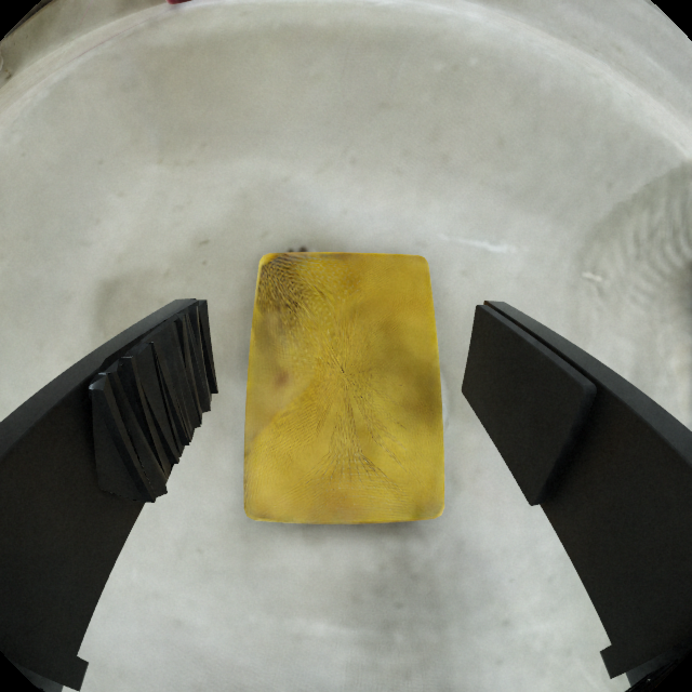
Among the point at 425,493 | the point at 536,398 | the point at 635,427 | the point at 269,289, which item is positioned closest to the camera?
the point at 635,427

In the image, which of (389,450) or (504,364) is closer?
(504,364)

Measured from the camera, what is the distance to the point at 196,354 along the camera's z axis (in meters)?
0.073

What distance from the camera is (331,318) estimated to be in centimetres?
11.9

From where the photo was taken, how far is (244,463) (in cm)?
10.3

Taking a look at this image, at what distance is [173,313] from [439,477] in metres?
0.098

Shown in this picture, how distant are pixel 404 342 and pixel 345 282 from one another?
33mm

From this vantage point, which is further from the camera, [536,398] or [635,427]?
[536,398]

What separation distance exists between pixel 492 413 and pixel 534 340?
0.072 feet

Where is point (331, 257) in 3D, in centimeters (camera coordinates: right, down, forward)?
(-0.6, -3.6, 12.7)

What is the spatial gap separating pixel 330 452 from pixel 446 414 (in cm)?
6.5

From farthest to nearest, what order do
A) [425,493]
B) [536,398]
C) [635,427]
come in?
1. [425,493]
2. [536,398]
3. [635,427]

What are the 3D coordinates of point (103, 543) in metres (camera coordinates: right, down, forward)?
(-0.039, 0.031, 0.033)

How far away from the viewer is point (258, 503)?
0.323 ft

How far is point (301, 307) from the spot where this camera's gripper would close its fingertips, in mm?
43

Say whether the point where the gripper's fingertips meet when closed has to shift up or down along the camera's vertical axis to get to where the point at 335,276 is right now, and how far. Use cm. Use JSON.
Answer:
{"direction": "up", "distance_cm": 2.9}

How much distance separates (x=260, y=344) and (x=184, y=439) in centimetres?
5.7

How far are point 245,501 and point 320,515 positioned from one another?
0.087 feet

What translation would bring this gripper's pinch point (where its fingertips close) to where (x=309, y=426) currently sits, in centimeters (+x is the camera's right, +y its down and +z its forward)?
(-1.1, 2.7, 2.4)

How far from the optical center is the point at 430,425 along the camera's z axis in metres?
0.109

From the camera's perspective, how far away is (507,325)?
6.3 cm

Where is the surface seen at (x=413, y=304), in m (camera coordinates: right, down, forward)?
(0.027, -0.016, 0.122)

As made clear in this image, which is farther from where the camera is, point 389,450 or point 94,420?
point 389,450

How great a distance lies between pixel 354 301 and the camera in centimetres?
12.2

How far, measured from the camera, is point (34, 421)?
0.083 ft

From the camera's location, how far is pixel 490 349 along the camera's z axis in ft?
0.234

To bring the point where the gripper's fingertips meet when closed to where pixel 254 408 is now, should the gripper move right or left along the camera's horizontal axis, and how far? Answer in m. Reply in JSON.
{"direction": "left", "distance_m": 0.031}
